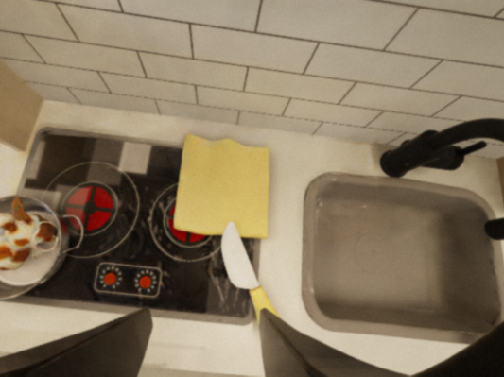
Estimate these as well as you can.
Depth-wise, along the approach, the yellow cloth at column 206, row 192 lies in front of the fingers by 7 inches.
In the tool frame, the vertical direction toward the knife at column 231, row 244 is down.
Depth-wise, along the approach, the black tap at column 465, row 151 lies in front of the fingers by 8 inches.
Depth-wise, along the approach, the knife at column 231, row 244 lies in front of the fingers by 6 inches.
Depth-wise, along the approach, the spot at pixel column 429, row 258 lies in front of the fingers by 8 inches.
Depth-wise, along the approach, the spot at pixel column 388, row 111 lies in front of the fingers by 8 inches.
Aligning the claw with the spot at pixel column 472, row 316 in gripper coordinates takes 12 inches right and 7 inches down.
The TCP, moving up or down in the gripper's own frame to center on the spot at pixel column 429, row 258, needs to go 6 inches down.
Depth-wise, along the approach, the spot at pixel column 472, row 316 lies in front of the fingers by 5 inches.
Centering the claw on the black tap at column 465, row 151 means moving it 10 inches right and 0 inches up.
